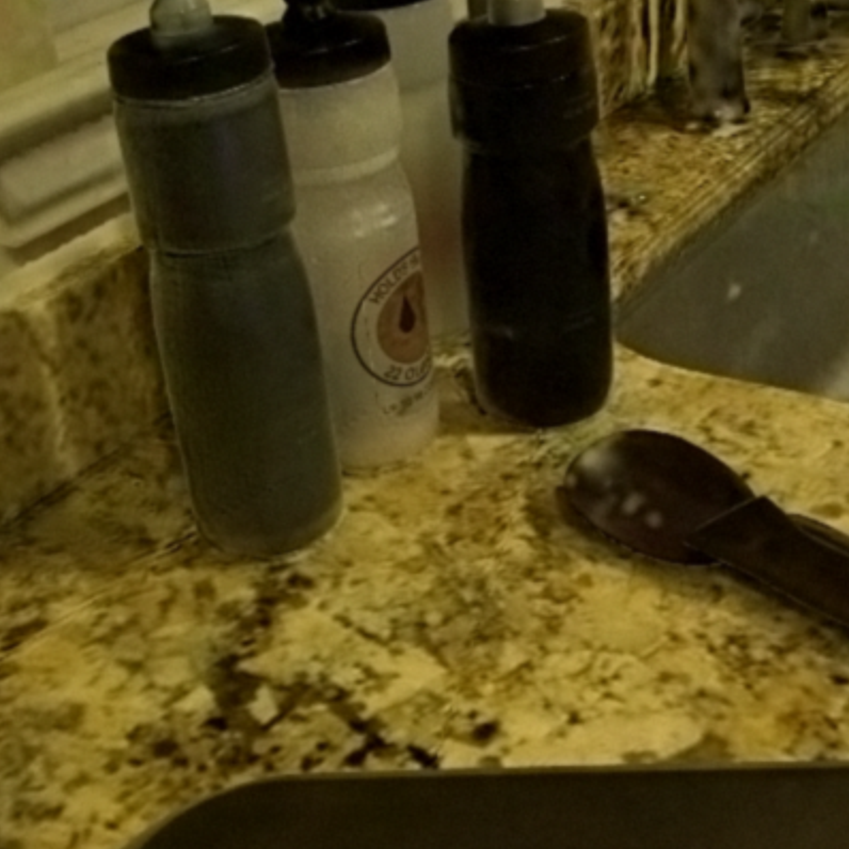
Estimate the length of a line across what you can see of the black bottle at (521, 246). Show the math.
Real size ≈ 7.1 cm
Edge pixels: (460, 252), (607, 240)
Size in the image = √((607 − 460)² + (252 − 240)²) = 147 px
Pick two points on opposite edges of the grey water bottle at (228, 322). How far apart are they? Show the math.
Real size ≈ 7.1 cm
Edge pixels: (156, 334), (315, 308)
Size in the image = √((315 − 156)² + (334 − 308)²) = 161 px
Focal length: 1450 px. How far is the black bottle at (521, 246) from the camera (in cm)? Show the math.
Depth = focal length × real size ÷ size in the image = 1450 × 7.1 ÷ 147 = 70.0 cm
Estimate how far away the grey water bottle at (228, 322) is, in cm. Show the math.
Depth = focal length × real size ÷ size in the image = 1450 × 7.1 ÷ 161 = 63.9 cm
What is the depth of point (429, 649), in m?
0.59
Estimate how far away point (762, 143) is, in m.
1.06
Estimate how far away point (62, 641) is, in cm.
63.5
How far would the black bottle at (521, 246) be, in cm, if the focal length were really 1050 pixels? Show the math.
Depth = focal length × real size ÷ size in the image = 1050 × 7.1 ÷ 147 = 50.7 cm
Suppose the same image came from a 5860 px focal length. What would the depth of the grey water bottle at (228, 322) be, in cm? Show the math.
Depth = focal length × real size ÷ size in the image = 5860 × 7.1 ÷ 161 = 258.4 cm
